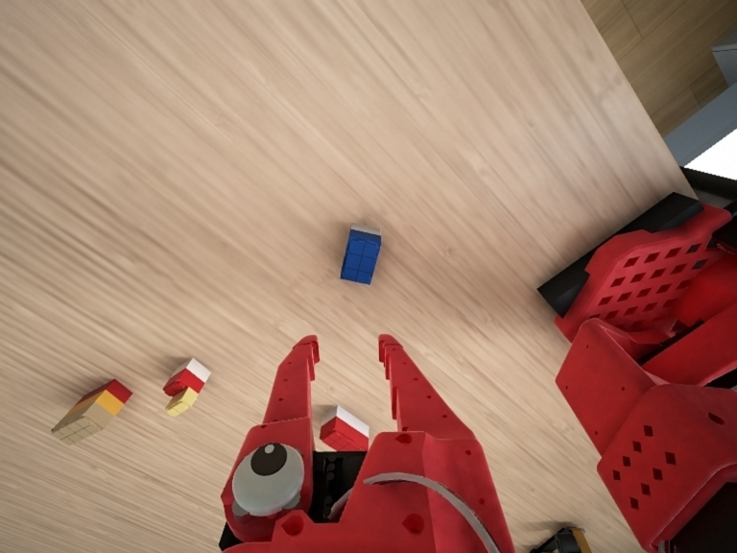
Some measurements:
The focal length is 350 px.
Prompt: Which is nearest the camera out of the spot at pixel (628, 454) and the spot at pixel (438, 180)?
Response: spot at pixel (628, 454)

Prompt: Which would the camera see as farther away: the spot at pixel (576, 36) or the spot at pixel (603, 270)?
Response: spot at pixel (603, 270)

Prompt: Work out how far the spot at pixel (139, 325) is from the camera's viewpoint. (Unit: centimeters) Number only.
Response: 21.5

